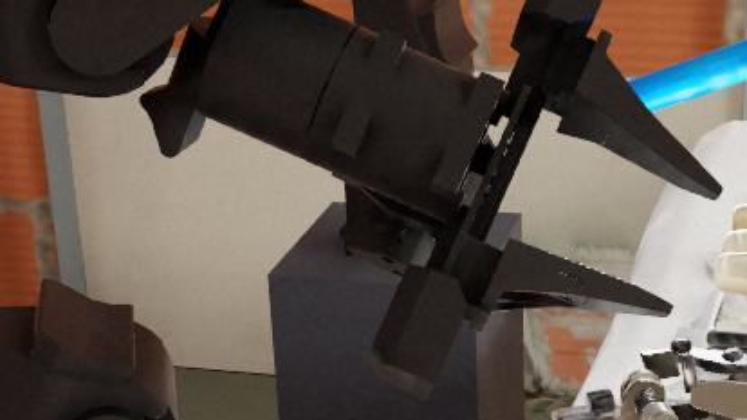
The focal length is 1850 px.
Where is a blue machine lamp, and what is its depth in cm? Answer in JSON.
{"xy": [686, 78], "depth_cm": 83.6}
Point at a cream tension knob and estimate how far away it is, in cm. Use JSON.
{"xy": [735, 274], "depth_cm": 72.2}
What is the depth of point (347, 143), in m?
0.698
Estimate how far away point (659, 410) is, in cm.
72.7
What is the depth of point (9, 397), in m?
0.738
